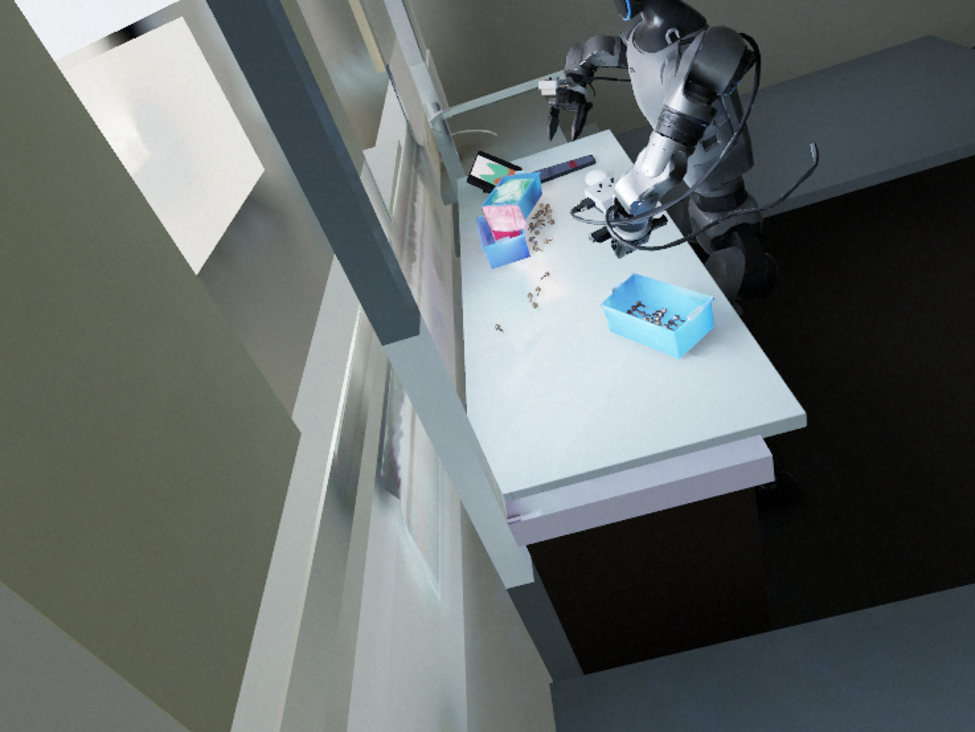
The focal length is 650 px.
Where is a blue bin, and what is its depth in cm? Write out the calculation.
Pixel: (680, 338)
Edges: (607, 298), (708, 332)
Span in the image = √((708 - 607)² + (332 - 298)²) = 107 px
Real span ≈ 15.9 cm
Depth = focal length · real span / span in the image = 650 · 15.9 / 107 = 96.6 cm
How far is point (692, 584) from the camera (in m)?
1.059
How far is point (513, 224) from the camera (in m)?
1.306
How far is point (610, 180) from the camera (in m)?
0.978
